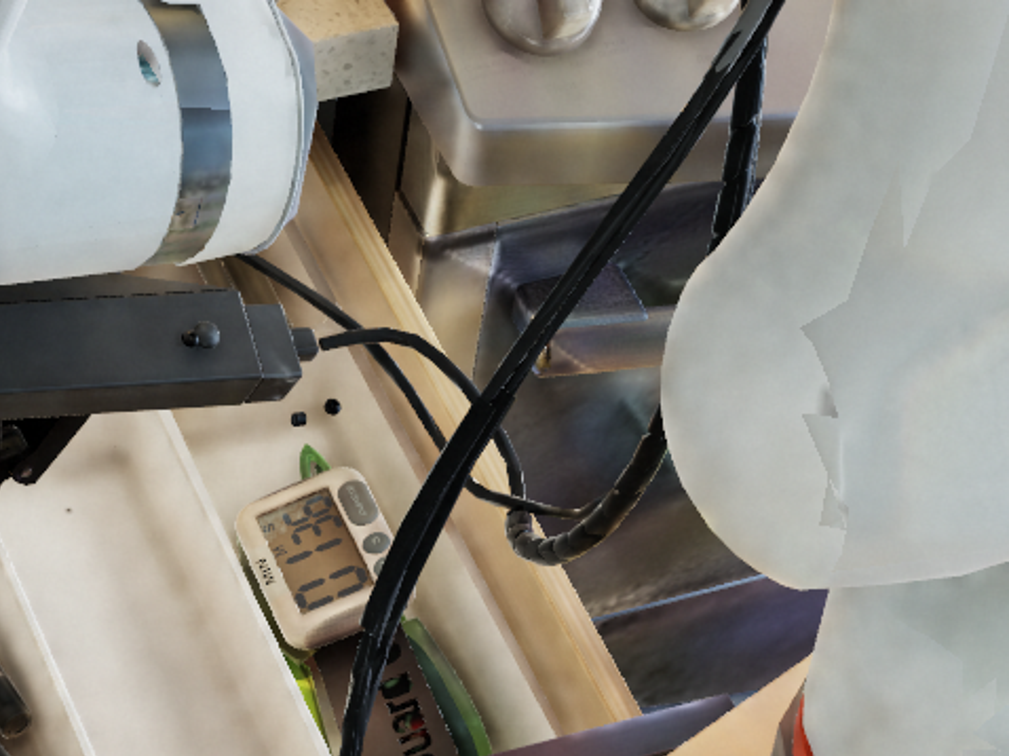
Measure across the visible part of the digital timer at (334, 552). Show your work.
True size ≈ 6.0 cm
Edge pixels: (259, 586), (388, 529)
Size in pixels = √((388 - 259)² + (586 - 529)²) = 141 px
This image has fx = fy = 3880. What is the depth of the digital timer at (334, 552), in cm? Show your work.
Depth = focal length × true size / size in pixels = 3880 × 6.0 / 141 = 165.1 cm
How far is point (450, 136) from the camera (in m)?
1.66
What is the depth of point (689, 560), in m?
1.99
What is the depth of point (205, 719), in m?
1.63
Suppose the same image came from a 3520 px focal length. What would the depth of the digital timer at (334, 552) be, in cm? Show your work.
Depth = focal length × true size / size in pixels = 3520 × 6.0 / 141 = 149.8 cm
